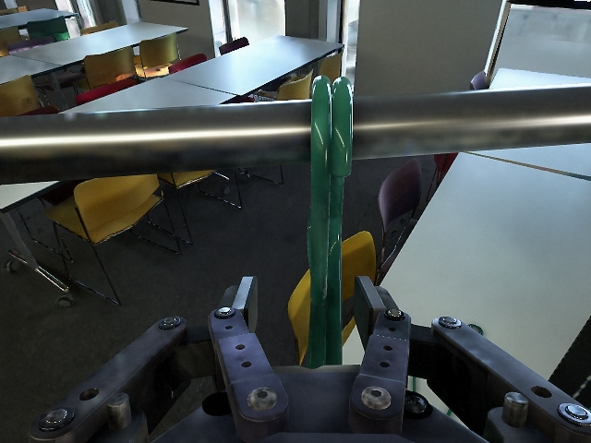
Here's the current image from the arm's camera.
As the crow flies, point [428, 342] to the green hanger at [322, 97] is 3.7in.
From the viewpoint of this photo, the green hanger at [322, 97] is 5.7in away.
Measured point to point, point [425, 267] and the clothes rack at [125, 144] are 50.4in apart.
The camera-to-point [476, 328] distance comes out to 43.8in.
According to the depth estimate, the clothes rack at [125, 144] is 5.8in from the camera.
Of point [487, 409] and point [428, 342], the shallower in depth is point [487, 409].
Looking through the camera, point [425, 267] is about 51.8in away.
